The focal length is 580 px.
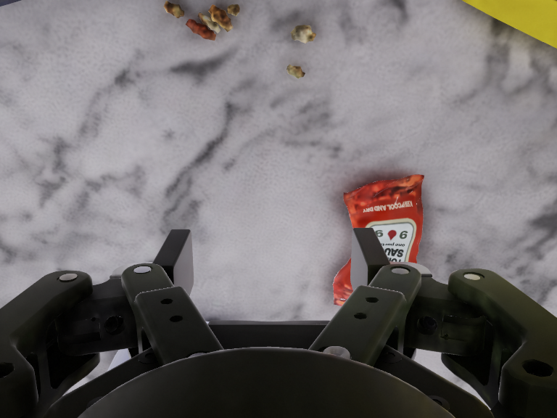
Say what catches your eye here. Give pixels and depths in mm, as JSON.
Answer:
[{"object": "reddish-brown chunk", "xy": [209, 33], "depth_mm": 220}]

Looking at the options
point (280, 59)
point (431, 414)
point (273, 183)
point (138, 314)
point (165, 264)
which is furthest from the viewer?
point (273, 183)

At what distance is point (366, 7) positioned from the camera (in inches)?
8.63

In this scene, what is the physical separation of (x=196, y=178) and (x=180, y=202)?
1.5cm

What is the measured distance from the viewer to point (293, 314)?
0.285 meters

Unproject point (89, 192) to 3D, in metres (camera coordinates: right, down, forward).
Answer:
(-0.083, -0.007, 0.254)

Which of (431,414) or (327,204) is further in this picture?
(327,204)

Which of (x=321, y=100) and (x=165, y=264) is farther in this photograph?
(x=321, y=100)

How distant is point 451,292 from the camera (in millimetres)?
155

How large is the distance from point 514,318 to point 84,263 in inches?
7.91

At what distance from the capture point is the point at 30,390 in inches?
4.42

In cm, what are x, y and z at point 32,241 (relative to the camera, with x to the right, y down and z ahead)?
(-11.3, 1.5, 26.5)

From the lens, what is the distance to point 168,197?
25.5 centimetres

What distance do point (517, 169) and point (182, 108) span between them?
14.6 centimetres

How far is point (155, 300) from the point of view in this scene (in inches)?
5.25

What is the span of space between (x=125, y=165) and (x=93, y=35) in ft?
0.179

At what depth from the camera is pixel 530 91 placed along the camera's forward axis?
0.769 feet

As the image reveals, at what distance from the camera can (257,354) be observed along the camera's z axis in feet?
0.243
